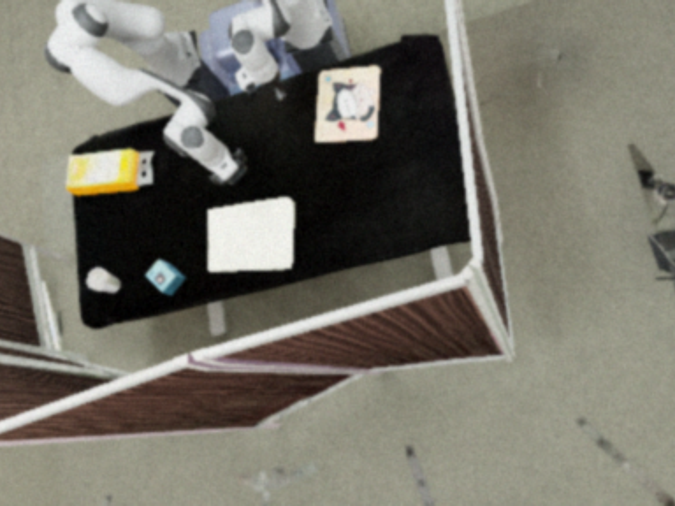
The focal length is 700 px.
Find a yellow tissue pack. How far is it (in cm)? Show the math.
Pixel: (99, 174)
Opposite edges: (67, 175), (151, 167)
Size in the image = √((151 − 67)² + (175 − 167)²) = 84 px
Real size ≈ 31.5 cm
Distance from the camera = focal length × real size / size in the image = 700 × 31.5 / 84 = 262.5 cm
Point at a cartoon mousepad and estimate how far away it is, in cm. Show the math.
Pixel: (357, 129)
Opposite edges: (318, 104), (377, 104)
Size in the image = 377 − 318 = 59 px
Real size ≈ 20.1 cm
Distance from the camera = focal length × real size / size in the image = 700 × 20.1 / 59 = 238.5 cm
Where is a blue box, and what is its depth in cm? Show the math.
Pixel: (174, 278)
Opposite edges: (153, 264), (177, 288)
Size in the image = √((177 − 153)² + (288 − 264)²) = 34 px
Real size ≈ 11.3 cm
Distance from the camera = focal length × real size / size in the image = 700 × 11.3 / 34 = 232.6 cm
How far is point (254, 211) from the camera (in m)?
2.333
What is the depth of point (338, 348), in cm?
144.3
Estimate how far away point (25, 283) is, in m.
3.024
